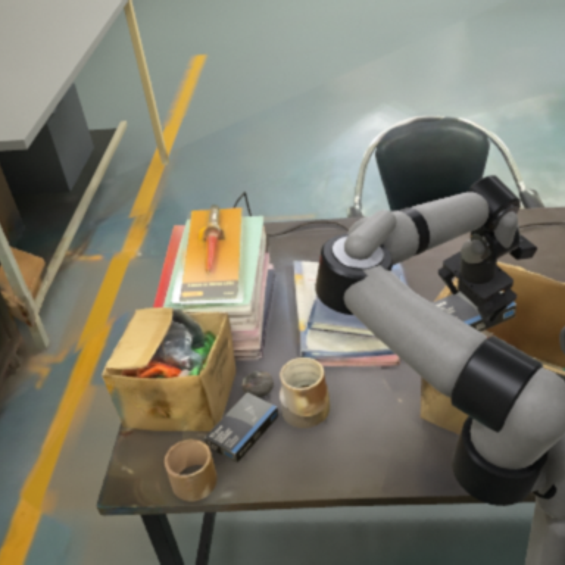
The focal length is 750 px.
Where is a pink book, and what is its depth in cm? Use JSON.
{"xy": [370, 359], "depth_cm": 160.0}
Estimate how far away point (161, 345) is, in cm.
149.3
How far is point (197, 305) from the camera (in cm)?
155.5
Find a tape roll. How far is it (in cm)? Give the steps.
Position in the image: (302, 402)
Endpoints: (298, 357), (310, 416)
Apparent span = √((310 − 298)² + (416 − 357)²) = 60 px
Actual span ≈ 11.6 cm
Distance from the camera = focal length × actual span ÷ apparent span = 750 × 11.6 ÷ 60 = 145.0 cm
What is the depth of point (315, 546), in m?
2.13
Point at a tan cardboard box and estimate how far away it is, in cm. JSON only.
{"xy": [199, 392], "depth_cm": 141.5}
